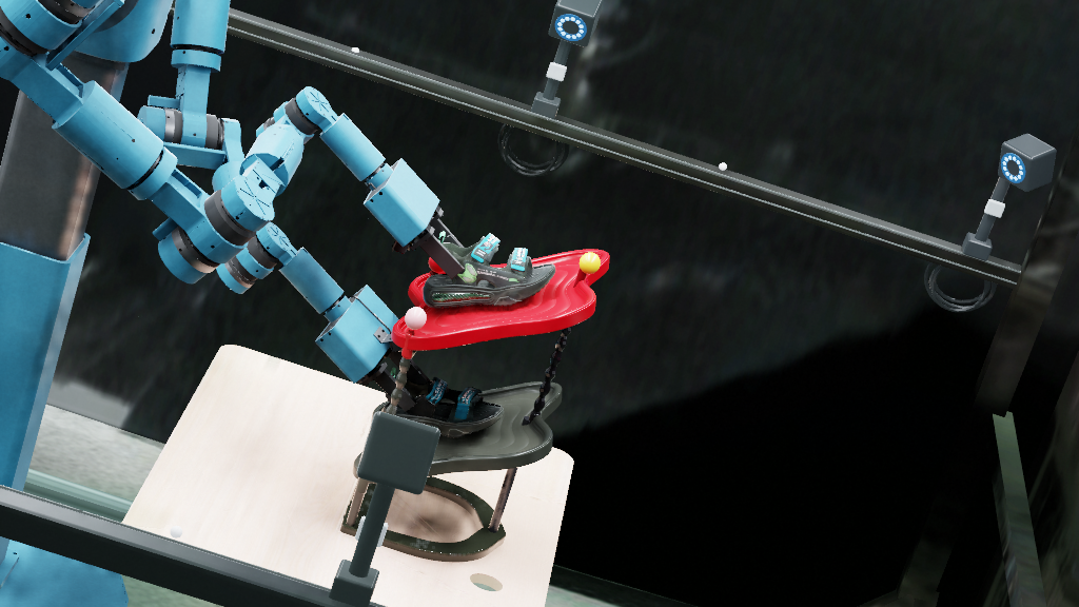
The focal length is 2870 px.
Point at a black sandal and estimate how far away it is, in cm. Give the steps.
Location: (484, 284)
Endpoints: (488, 304), (490, 233)
Size in the image = √((490 − 488)² + (304 − 233)²) = 71 px
Physical size ≈ 10.3 cm
Distance from the camera = focal length × physical size / size in the image = 2870 × 10.3 / 71 = 416.4 cm
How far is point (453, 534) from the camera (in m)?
4.23
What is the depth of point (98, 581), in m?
4.46
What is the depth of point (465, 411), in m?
4.13
